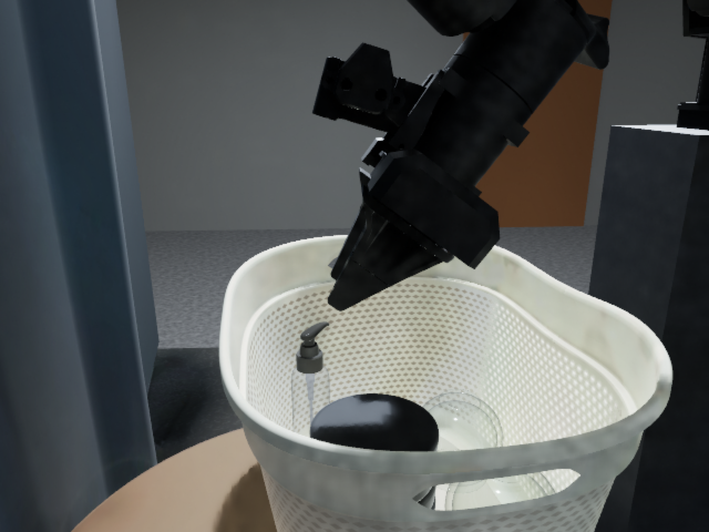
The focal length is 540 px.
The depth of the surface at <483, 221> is 0.240 metres.
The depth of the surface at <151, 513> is 0.499 metres.
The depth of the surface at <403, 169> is 0.234 metres.
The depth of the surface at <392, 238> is 0.299 metres.
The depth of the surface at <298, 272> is 0.578 metres.
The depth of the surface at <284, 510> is 0.321 metres.
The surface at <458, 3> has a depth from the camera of 0.256 metres.
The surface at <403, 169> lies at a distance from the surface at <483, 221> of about 0.043 metres.
